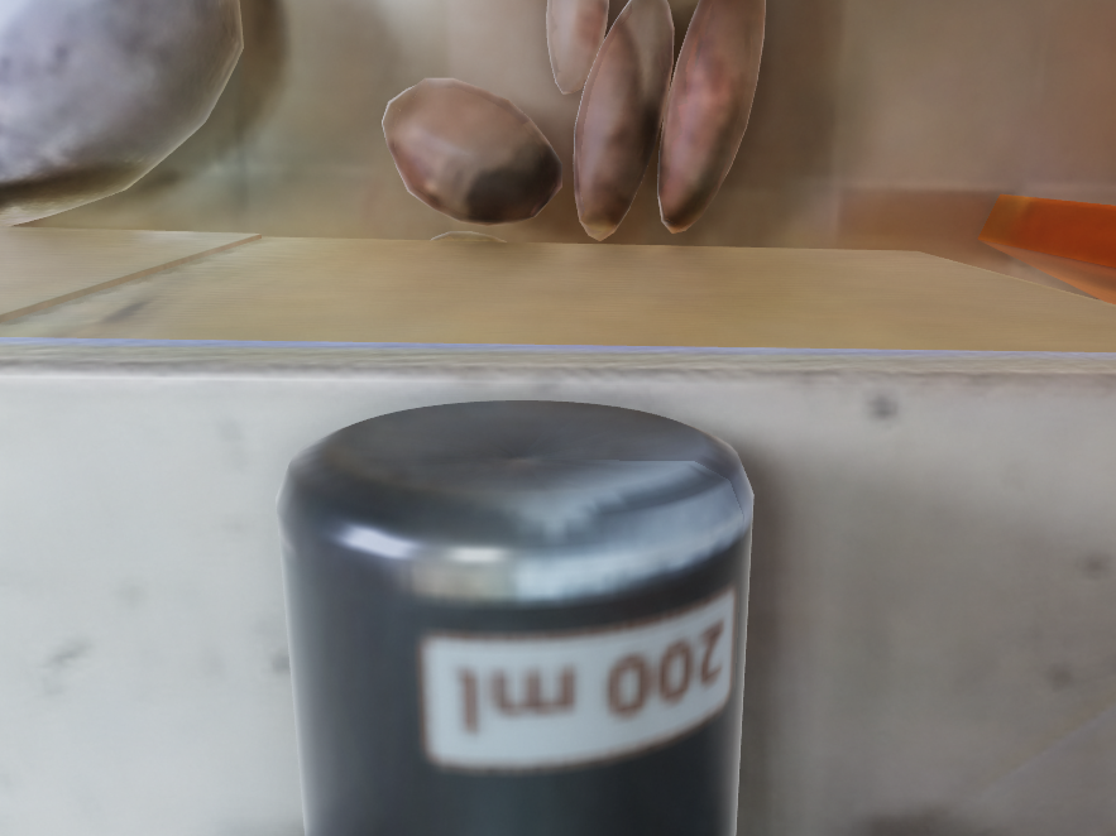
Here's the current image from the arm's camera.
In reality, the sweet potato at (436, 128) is thirteen centimetres wide.
